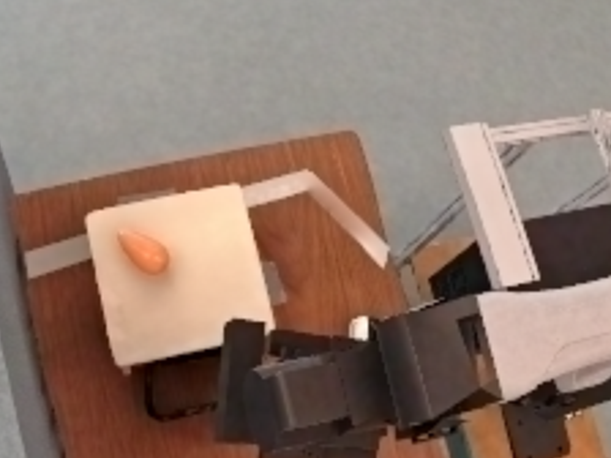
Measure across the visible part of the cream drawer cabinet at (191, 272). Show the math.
Actual size ≈ 15.1 cm
Edge pixels: (101, 295), (259, 255)
Apparent size = √((259 - 101)² + (295 - 255)²) = 163 px
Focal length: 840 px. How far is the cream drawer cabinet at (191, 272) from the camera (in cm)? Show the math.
Depth = focal length × actual size / apparent size = 840 × 15.1 / 163 = 77.8 cm
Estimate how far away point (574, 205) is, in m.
1.441
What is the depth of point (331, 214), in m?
0.918
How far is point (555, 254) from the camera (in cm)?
124.1
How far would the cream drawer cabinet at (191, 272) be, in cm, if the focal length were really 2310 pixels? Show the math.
Depth = focal length × actual size / apparent size = 2310 × 15.1 / 163 = 214.0 cm
